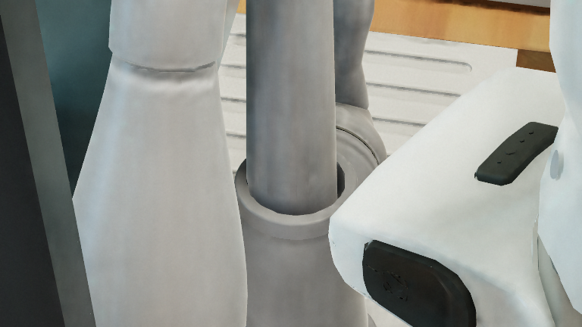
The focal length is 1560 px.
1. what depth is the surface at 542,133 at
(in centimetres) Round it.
about 32 centimetres
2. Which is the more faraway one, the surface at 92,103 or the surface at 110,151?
the surface at 92,103
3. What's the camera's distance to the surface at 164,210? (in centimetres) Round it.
about 28 centimetres
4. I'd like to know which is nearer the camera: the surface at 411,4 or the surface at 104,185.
the surface at 104,185
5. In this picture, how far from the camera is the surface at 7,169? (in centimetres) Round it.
about 17 centimetres
